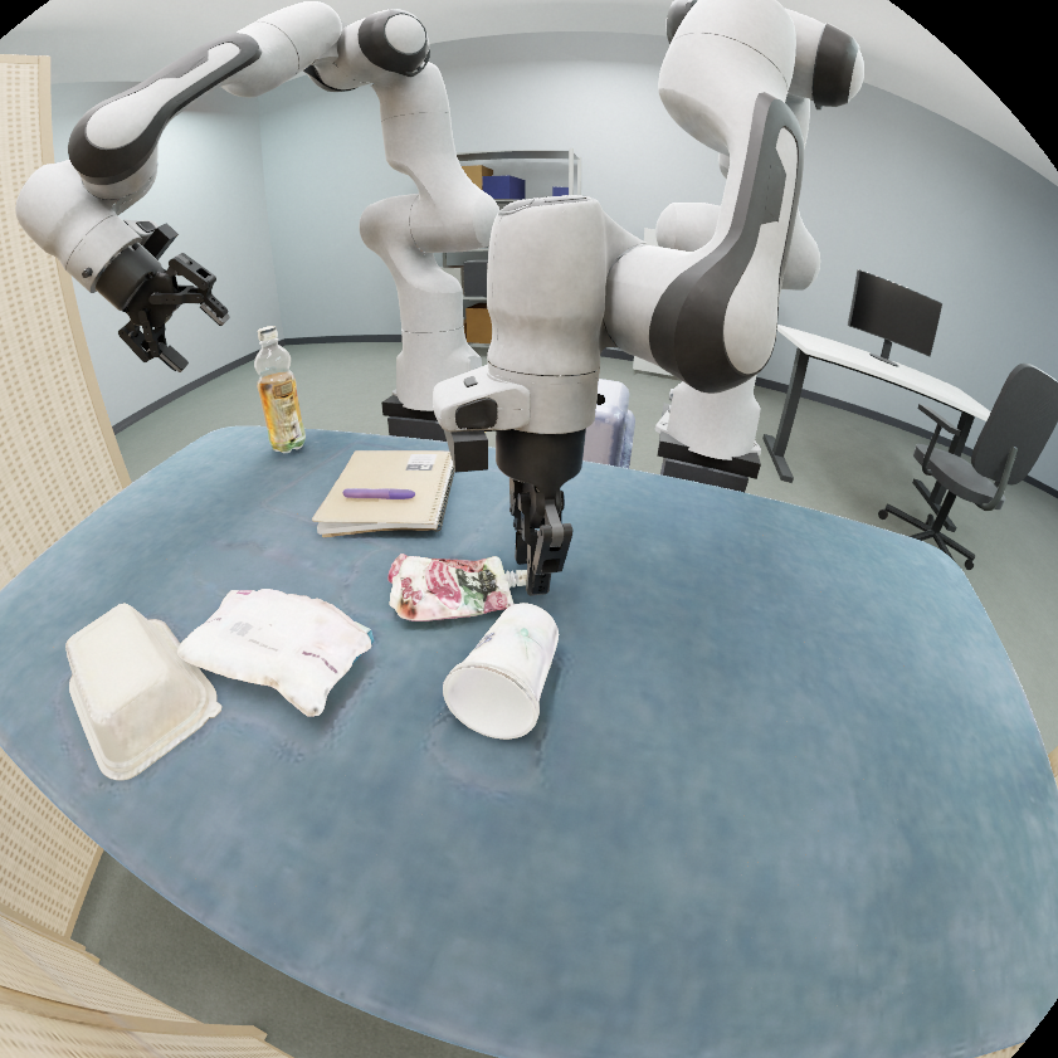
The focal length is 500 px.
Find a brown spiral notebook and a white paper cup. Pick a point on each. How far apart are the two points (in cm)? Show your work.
Brown spiral notebook: at (390, 469), depth ≈ 67.6 cm
White paper cup: at (471, 692), depth ≈ 38.8 cm
Difference across the image ≈ 27.0 cm
Depth difference = 67.6 − 38.8 = 28.8 cm
Total distance = √(difference across the image² + depth difference²) = √(27.0² + 28.8²) = 39.5 cm
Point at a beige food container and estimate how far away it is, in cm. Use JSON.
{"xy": [122, 681], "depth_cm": 34.6}
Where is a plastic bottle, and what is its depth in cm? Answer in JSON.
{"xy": [277, 395], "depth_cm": 70.0}
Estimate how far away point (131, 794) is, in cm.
31.7
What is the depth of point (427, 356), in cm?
78.6
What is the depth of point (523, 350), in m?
0.32
